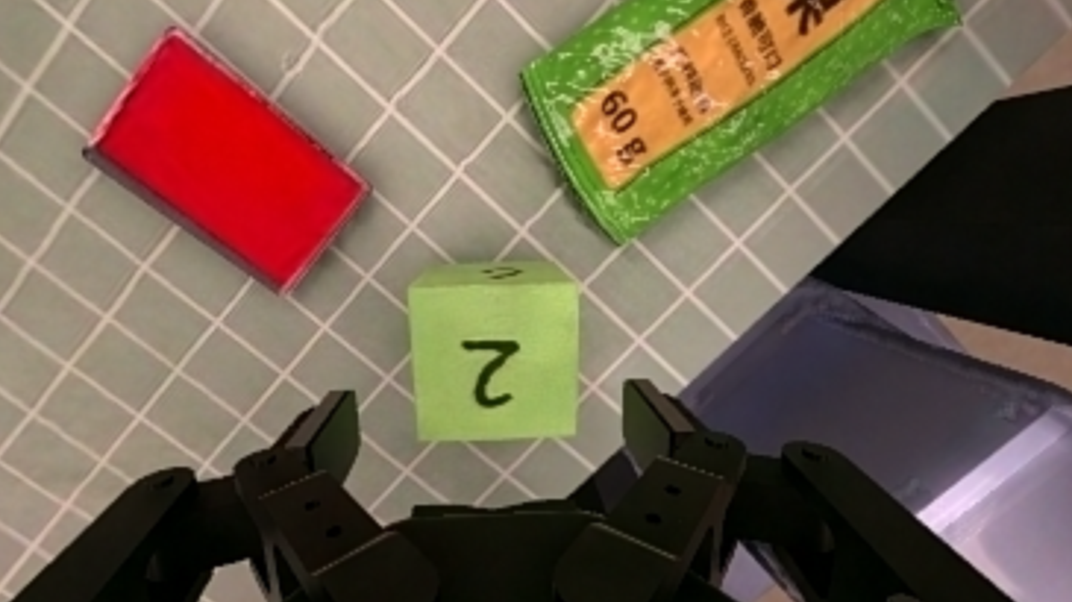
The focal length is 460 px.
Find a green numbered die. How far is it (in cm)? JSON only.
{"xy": [503, 359], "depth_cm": 19.6}
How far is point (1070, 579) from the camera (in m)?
0.28
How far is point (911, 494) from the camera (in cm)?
28.3
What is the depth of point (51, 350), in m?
0.27
